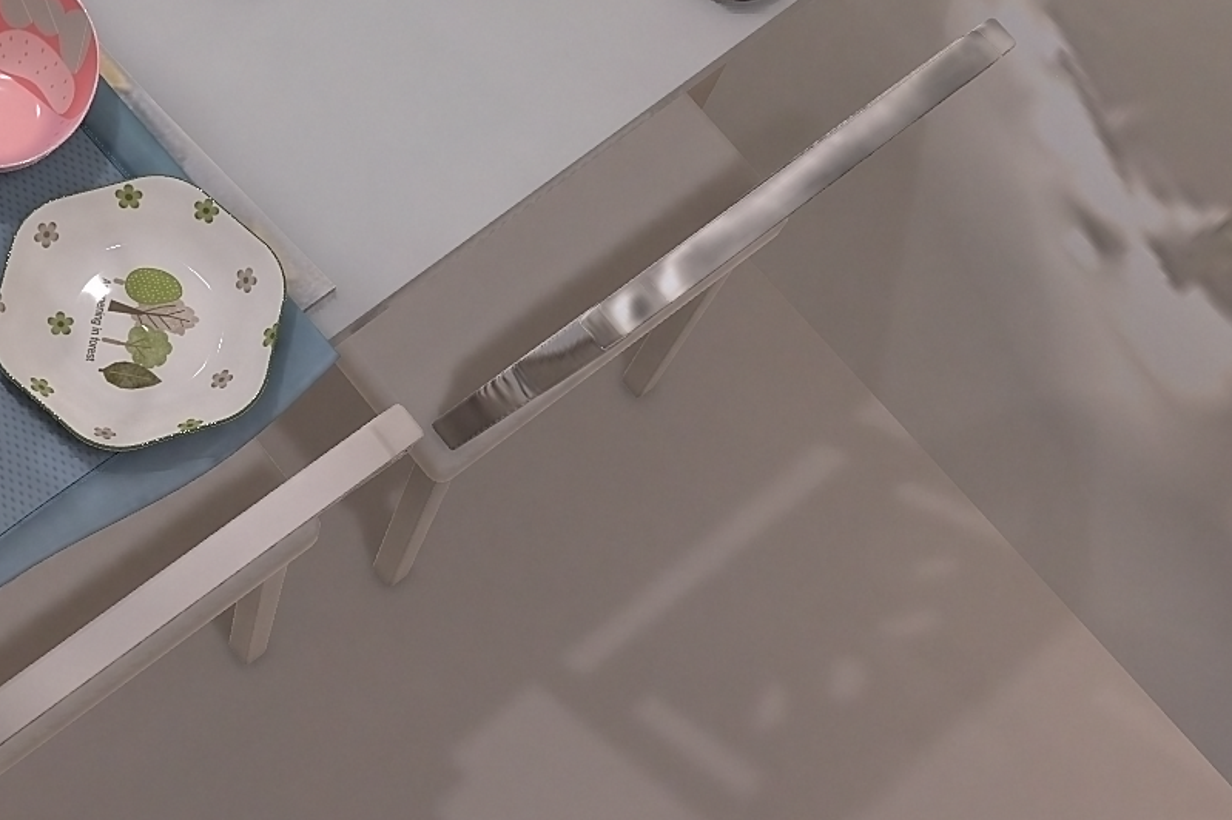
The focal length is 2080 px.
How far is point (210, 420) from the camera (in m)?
1.35
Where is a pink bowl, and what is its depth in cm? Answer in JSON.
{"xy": [10, 45], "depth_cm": 143.5}
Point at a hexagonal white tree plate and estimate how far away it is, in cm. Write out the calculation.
Pixel: (97, 272)
Edges: (26, 215), (249, 407)
Apparent size = sqrt((249 - 26)^2 + (407 - 215)^2) = 294 px
Physical size: about 19.8 cm
Distance = focal length * physical size / apparent size = 2080 * 19.8 / 294 = 140.1 cm
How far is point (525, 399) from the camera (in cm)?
150.6
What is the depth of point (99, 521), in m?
1.35
